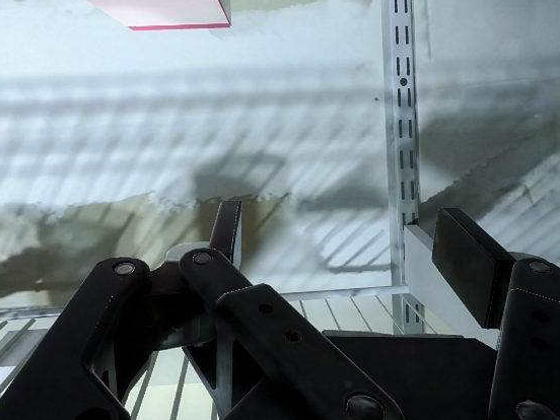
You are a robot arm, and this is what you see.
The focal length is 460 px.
What's the depth to the spot at pixel (446, 196) in centimeters? Round it. 51 centimetres
I'd like to know the distance between the spot at pixel (88, 221) and the spot at pixel (446, 196). Use centimeters. Round it. 38 centimetres
Given 25 centimetres, is the spot at pixel (88, 221) nearer the camera than that? Answer yes or no. No
Camera-wise, the spot at pixel (474, 274) or the spot at pixel (457, 98), which is closer? The spot at pixel (474, 274)
Find out if the spot at pixel (559, 145) is farther than 20 centimetres from the camera
Answer yes or no. Yes
